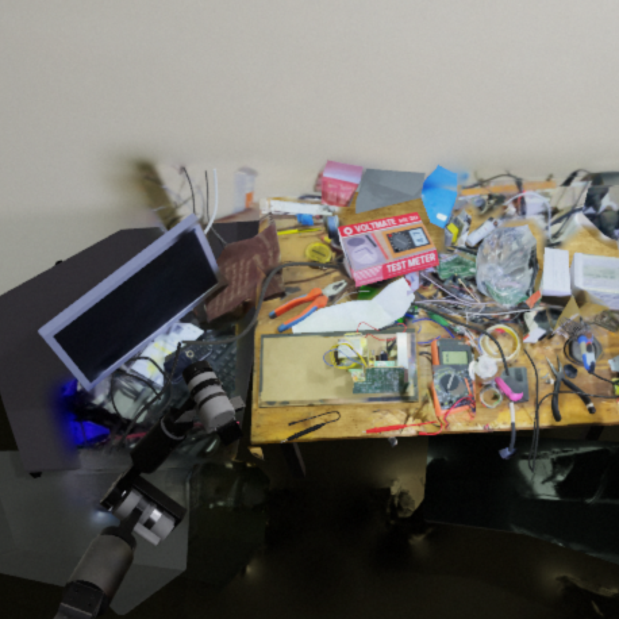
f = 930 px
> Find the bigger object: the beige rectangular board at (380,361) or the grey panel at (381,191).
the beige rectangular board
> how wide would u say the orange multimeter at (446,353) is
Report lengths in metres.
0.09 m
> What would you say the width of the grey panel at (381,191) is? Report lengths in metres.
0.08 m
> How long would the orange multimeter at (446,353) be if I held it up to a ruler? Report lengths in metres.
0.20 m
